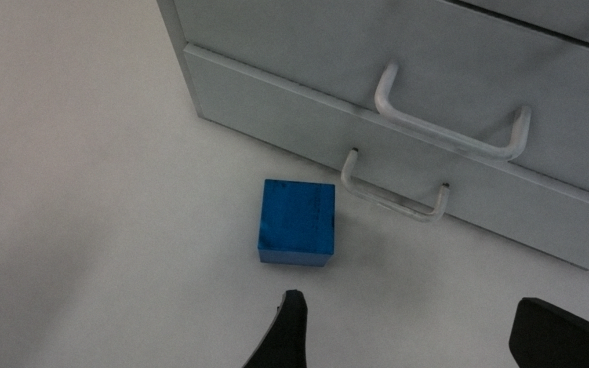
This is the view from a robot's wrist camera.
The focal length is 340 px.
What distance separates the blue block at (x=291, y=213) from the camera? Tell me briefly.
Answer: The distance between the lens and the blue block at (x=291, y=213) is 22.1 centimetres.
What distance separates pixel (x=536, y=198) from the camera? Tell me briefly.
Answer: The distance between the lens and pixel (x=536, y=198) is 19.9 centimetres.
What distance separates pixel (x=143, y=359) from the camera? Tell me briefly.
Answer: The distance between the lens and pixel (x=143, y=359) is 22.6 centimetres.
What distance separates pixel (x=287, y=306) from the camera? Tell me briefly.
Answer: The distance between the lens and pixel (x=287, y=306) is 9.7 centimetres.
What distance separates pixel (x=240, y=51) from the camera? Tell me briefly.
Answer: The distance between the lens and pixel (x=240, y=51) is 19.9 centimetres.
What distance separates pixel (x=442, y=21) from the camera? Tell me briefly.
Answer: The distance between the lens and pixel (x=442, y=21) is 13.6 centimetres.
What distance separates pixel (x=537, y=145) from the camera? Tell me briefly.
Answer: From where the picture was taken, pixel (x=537, y=145) is about 17.1 centimetres away.
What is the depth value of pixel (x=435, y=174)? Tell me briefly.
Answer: Pixel (x=435, y=174) lies at roughly 21.8 centimetres from the camera.
